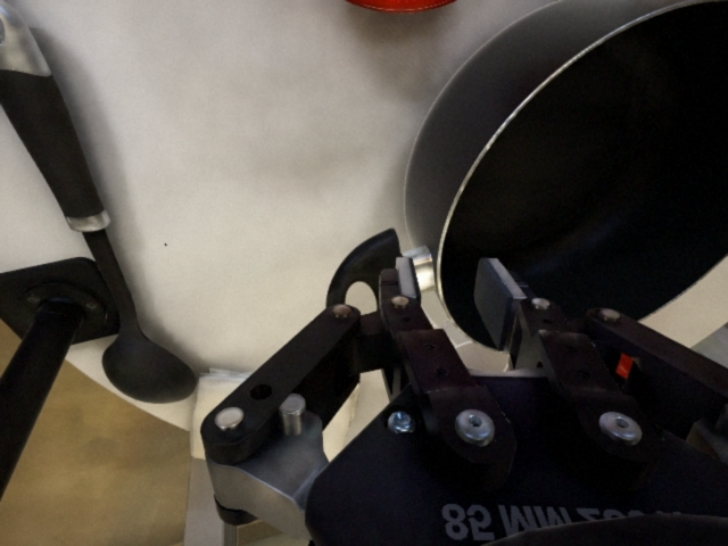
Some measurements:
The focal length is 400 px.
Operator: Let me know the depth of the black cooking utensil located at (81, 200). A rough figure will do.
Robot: 25cm.
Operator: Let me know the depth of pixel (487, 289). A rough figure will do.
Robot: 15cm.
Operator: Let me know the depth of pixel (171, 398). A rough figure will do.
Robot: 37cm.
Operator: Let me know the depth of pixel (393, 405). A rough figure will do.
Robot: 9cm.
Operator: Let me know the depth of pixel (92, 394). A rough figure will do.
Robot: 138cm.
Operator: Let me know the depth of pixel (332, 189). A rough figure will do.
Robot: 31cm.
